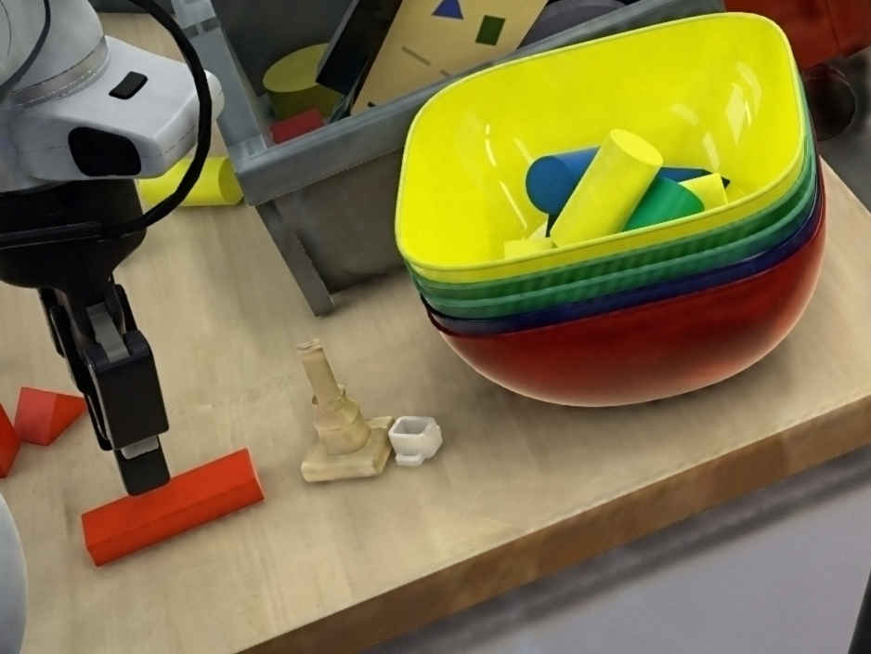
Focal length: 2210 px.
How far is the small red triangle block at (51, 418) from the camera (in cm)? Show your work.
Real span ≈ 3.2 cm
Edges: (16, 412), (72, 423)
Span in the image = √((72 − 16)² + (423 − 412)²) = 57 px
Depth = focal length × real span ÷ span in the image = 2210 × 3.2 ÷ 57 = 124.1 cm
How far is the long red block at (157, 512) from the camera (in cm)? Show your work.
Real span ≈ 9.0 cm
Edges: (85, 542), (257, 472)
Span in the image = √((257 − 85)² + (542 − 472)²) = 186 px
Depth = focal length × real span ÷ span in the image = 2210 × 9.0 ÷ 186 = 106.9 cm
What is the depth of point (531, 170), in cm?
110.2
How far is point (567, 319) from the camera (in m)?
1.003
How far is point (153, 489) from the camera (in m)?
1.071
